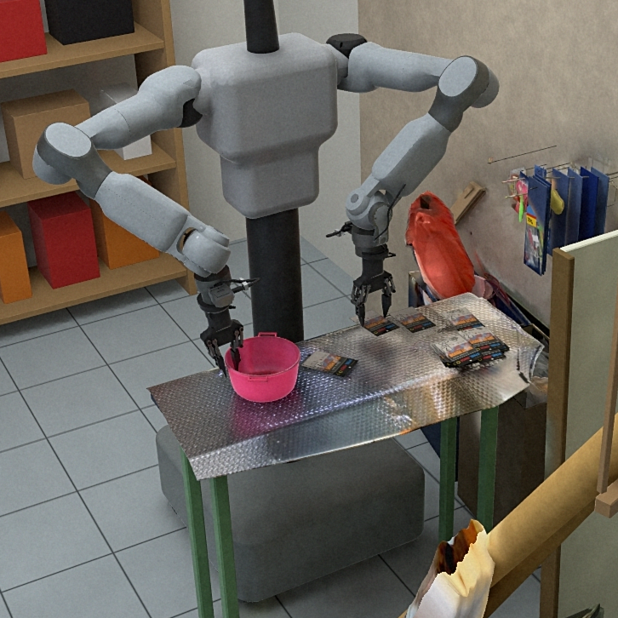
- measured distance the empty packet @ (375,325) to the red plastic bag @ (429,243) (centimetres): 58
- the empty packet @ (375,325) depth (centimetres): 284
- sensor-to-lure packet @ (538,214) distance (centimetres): 276
